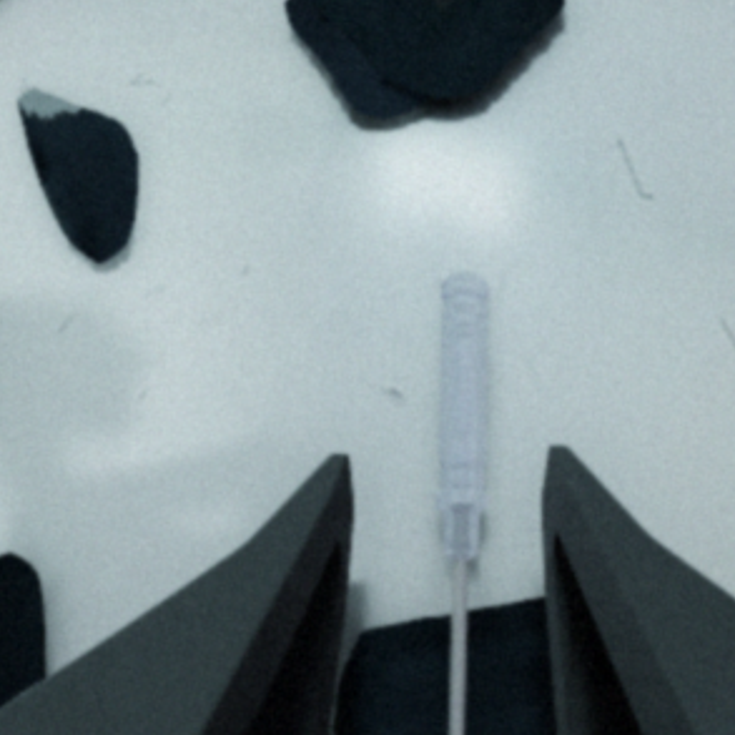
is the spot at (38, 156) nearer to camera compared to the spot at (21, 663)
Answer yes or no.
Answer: No
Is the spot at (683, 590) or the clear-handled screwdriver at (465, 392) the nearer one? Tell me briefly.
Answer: It looks like the spot at (683, 590) is nearer.
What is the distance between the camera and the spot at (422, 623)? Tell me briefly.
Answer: Approximately 0.134 m.
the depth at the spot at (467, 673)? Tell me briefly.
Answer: Looks like 0.129 m.
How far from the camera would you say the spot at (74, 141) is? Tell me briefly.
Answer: 0.162 m from the camera.
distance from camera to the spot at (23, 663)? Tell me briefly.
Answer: Roughly 0.137 m from the viewpoint.
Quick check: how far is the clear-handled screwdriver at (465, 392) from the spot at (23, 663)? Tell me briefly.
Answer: ~0.121 m
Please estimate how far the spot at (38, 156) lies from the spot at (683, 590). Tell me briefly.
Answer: approx 0.178 m
